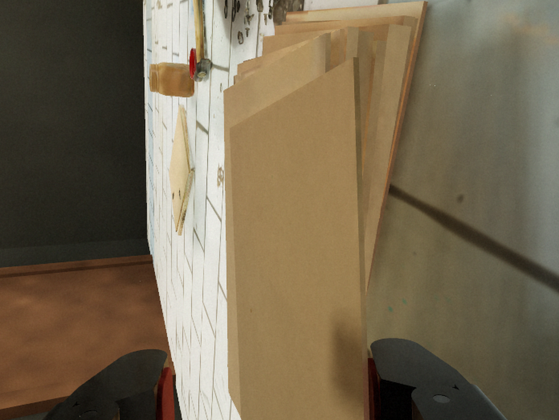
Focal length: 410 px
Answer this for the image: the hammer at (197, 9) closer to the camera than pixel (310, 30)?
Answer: no
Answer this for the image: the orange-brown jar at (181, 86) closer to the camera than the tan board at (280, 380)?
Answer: no
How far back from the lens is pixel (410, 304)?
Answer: about 27 cm
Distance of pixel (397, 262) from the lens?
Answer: about 28 cm
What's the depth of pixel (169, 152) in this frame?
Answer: about 140 cm
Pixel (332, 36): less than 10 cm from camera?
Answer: no
